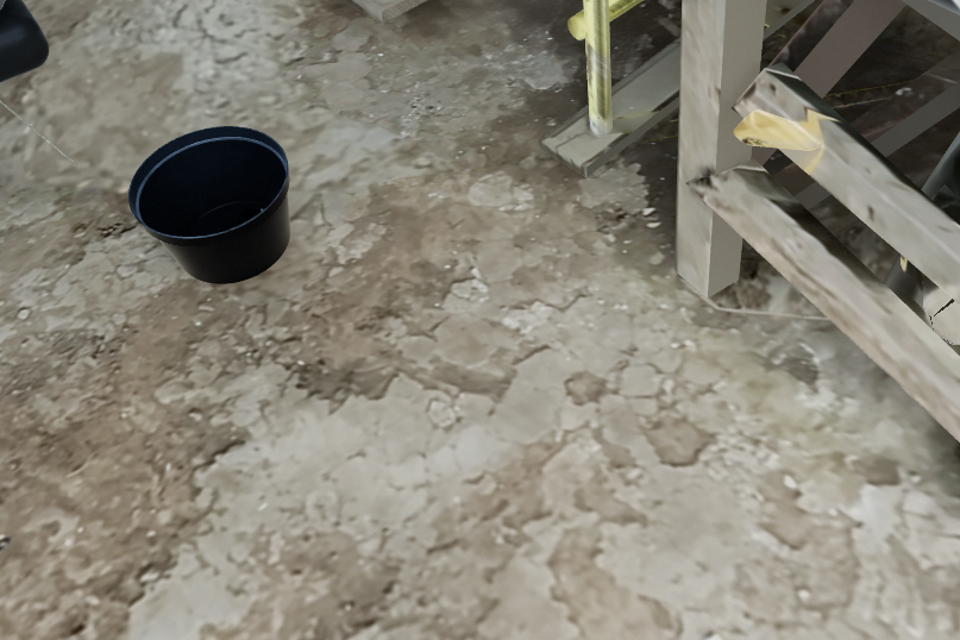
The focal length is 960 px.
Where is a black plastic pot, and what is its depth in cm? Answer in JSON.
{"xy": [234, 179], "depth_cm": 99.4}
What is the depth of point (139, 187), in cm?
91.8
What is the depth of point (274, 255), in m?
0.946
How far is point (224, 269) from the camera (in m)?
0.915
